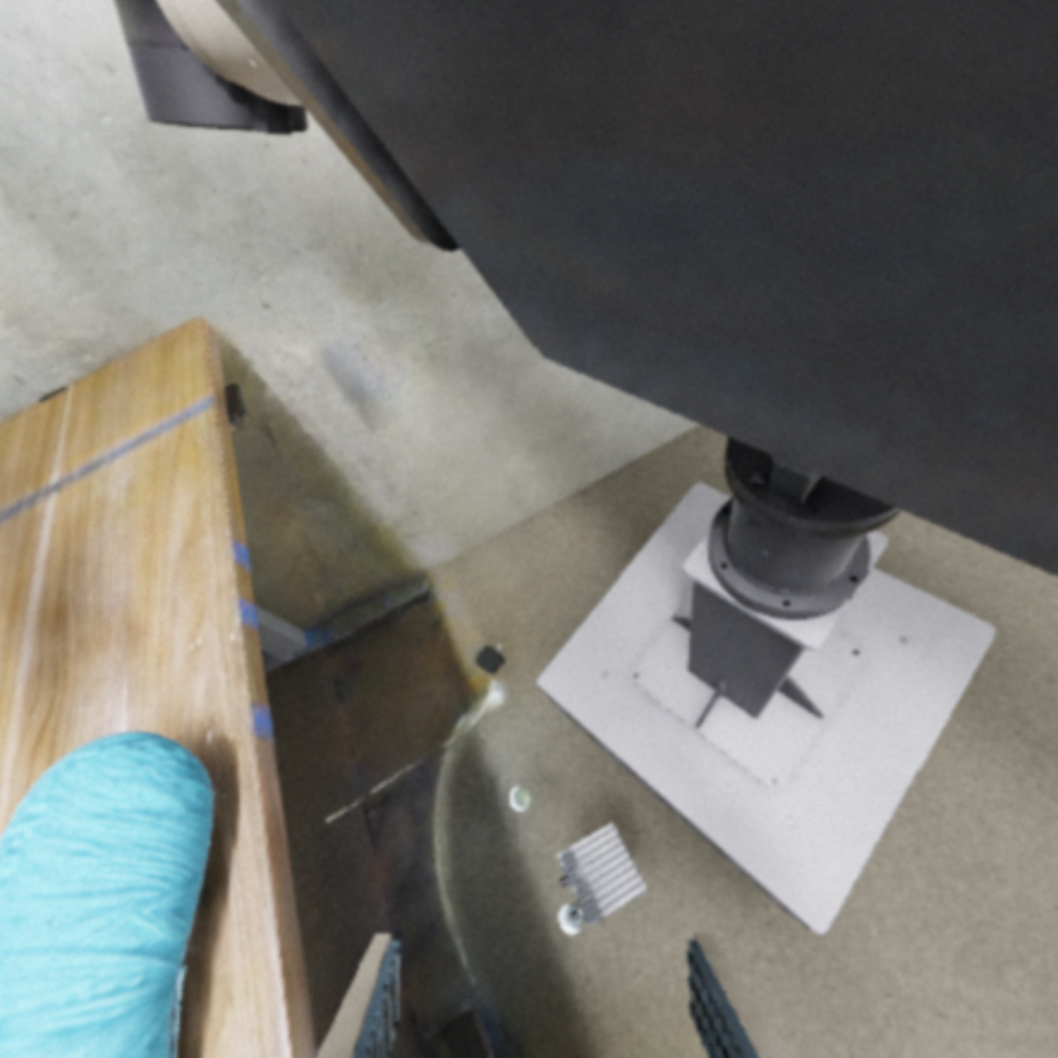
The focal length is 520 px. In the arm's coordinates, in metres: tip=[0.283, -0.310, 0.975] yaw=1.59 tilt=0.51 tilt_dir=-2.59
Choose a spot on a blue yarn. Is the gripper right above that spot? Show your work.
Blue yarn: pixel (82, 958)
Where the gripper would land: (655, 854)
Error right in the picture ~ -0.242 m
Error up in the picture ~ -0.024 m
Picture right, in the arm's axes = (cos(yaw), sin(yaw)) = (cos(1.59), sin(1.59)) = (-0.019, 1.000)
Picture up, in the arm's axes = (-sin(yaw), cos(yaw)) = (-1.000, -0.019)
Move = error right * picture right + error up * picture up = -0.242 * (-0.019, 1.000) + (-0.024) * (-1.000, -0.019) = (0.029, -0.242) m
Target = tip + move = (0.283, -0.310) + (0.029, -0.242) = (0.312, -0.552) m
Length of the move = sqrt(0.029**2 + (-0.242)**2) = 0.244 m
Lined up (within 0.02 m)? 0.244 >= 0.02, so no
